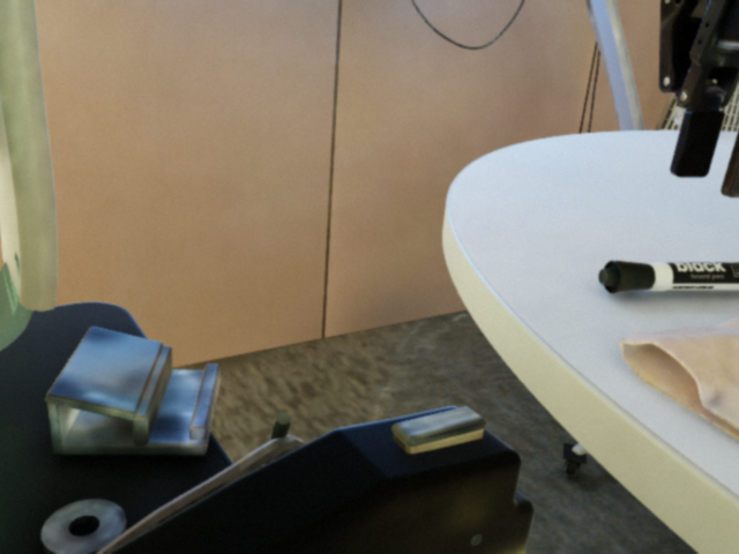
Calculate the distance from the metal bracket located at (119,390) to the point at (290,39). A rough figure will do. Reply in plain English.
The real-world distance between the metal bracket located at (119,390) and the point at (290,39) is approximately 1.5 m.
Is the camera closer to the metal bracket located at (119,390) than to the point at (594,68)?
yes
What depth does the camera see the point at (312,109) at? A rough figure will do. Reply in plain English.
The point at (312,109) is at a depth of 1.6 m.
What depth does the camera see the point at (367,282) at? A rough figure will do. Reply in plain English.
In camera coordinates, the point at (367,282) has a depth of 1.9 m.
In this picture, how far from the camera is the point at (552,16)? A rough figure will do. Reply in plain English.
The distance from the camera to the point at (552,16) is 1.9 m.
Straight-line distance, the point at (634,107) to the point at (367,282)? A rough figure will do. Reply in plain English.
The point at (634,107) and the point at (367,282) are 0.9 m apart.
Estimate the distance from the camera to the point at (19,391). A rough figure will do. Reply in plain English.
The point at (19,391) is at a depth of 0.2 m.
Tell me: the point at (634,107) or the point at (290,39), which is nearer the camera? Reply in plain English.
Of the point at (634,107) and the point at (290,39), the camera is closer to the point at (634,107).
